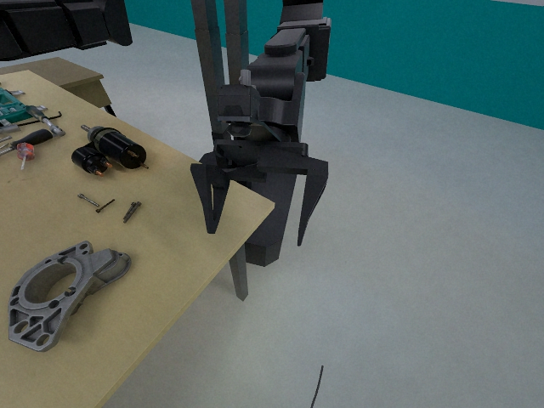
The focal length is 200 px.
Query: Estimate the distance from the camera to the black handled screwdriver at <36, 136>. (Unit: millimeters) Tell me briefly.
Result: Somewhere near 509 mm.
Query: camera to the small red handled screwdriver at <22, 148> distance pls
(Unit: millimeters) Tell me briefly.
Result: Maybe 474 mm.
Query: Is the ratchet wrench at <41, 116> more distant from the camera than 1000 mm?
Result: No.
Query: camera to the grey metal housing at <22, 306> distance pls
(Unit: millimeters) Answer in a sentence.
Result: I'd estimate 257 mm.
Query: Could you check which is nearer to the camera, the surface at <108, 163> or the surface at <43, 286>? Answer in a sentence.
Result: The surface at <43, 286> is closer to the camera.
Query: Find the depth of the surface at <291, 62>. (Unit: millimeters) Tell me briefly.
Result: About 232 mm from the camera.
